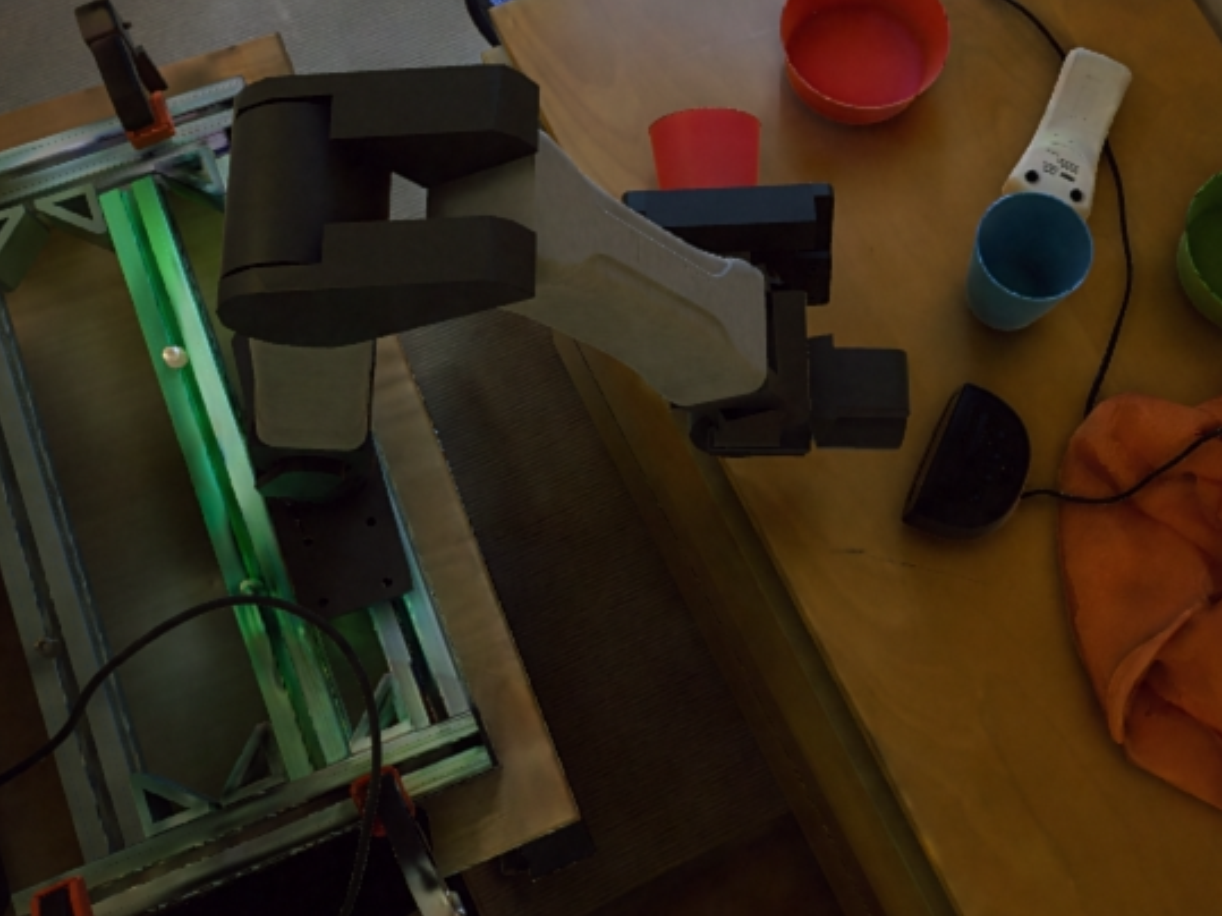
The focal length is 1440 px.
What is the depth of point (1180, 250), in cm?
100.6
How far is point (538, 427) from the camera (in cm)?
173.1
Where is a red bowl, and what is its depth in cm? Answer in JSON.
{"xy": [835, 53], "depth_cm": 104.4}
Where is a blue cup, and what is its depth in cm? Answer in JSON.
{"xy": [1025, 227], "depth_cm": 97.4}
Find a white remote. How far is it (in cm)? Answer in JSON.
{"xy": [1050, 164], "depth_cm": 99.7}
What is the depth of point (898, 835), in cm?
93.5
